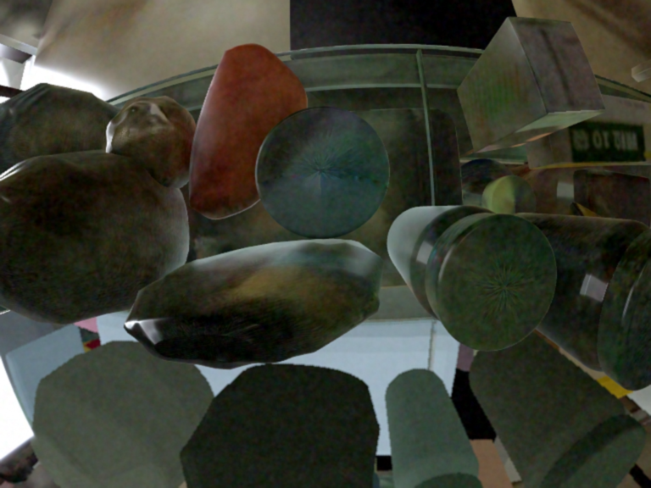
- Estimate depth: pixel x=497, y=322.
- 0.065 m.
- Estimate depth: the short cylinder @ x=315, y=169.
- 0.102 m.
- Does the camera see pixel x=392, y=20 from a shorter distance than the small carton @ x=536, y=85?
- No.
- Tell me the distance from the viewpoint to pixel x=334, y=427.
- 0.086 m.
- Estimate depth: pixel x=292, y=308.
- 0.063 m.
